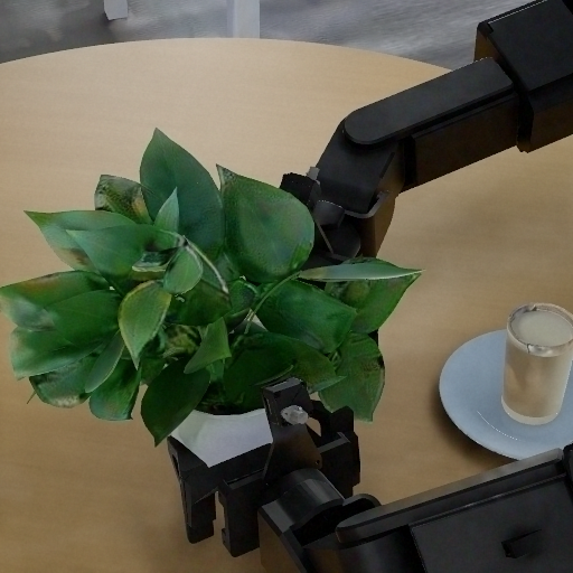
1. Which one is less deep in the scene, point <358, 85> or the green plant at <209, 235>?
green plant at <209, 235>
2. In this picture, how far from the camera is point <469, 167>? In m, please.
1.39
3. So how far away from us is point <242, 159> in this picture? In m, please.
1.40
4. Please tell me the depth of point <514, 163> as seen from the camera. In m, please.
1.40
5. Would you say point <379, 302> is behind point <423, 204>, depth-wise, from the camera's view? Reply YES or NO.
NO
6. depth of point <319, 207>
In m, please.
1.10
